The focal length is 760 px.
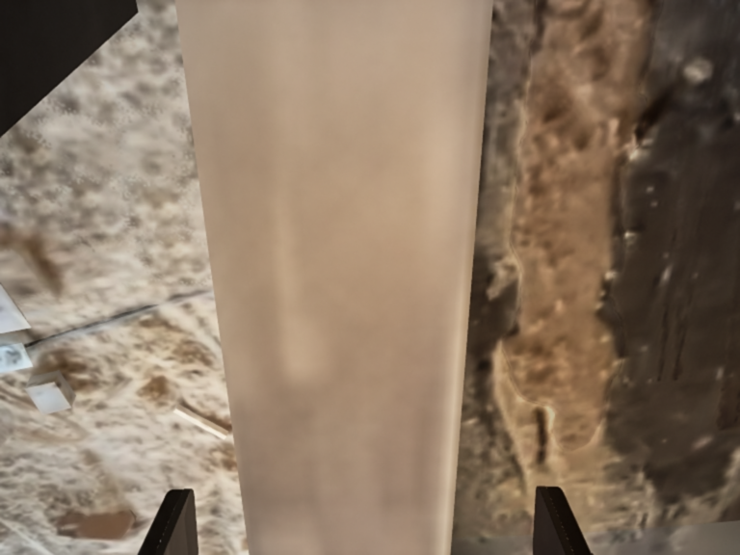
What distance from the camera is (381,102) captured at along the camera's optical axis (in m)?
0.133

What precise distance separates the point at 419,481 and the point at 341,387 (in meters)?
0.034

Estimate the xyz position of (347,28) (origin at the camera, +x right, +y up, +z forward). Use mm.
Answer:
(-4, 41, 126)

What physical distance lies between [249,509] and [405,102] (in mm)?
109

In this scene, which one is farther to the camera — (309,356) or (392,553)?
(392,553)

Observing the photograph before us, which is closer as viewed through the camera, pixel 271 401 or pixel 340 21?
pixel 340 21

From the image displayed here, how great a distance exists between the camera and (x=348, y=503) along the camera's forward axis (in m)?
0.186

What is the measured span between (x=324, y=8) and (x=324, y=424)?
91 mm

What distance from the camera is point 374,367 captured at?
16.4 cm

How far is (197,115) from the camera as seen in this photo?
134mm

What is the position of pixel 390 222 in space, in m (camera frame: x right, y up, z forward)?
(0.004, 0.011, 0.146)

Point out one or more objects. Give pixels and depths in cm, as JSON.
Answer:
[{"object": "small white block", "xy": [53, 388], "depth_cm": 124.9}]

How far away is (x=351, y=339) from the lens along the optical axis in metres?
0.160

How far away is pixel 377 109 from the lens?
13.4 centimetres

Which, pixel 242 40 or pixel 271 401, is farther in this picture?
pixel 271 401

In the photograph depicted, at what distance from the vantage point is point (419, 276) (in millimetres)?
152

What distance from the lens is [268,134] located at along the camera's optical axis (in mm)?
136

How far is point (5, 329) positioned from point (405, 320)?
3.309ft
